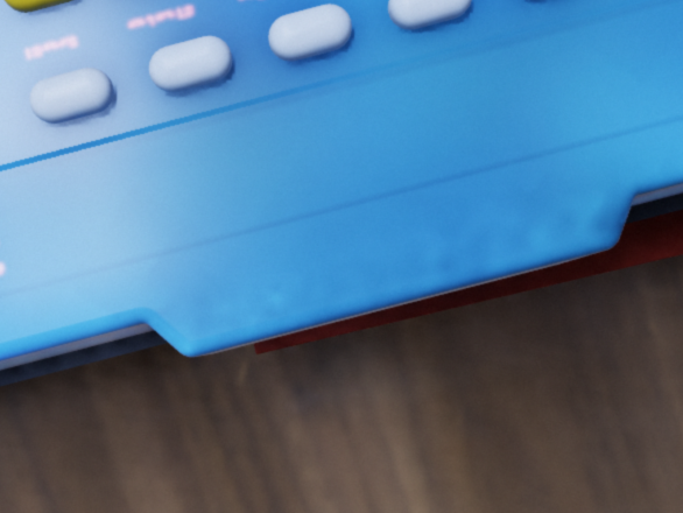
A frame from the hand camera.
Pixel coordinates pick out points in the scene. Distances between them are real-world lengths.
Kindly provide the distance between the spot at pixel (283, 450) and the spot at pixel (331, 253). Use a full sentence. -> The estimated distance from the spot at pixel (331, 253) to the spot at pixel (283, 450) is 94 mm.
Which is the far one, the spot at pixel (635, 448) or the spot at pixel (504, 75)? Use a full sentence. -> For the spot at pixel (635, 448) versus the spot at pixel (504, 75), the deeper object is the spot at pixel (635, 448).
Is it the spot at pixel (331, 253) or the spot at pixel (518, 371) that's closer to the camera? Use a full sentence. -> When the spot at pixel (331, 253) and the spot at pixel (518, 371) are compared by distance to the camera, the closer is the spot at pixel (331, 253).
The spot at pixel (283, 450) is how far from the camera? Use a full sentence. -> The distance between the camera and the spot at pixel (283, 450) comes out to 230 mm.
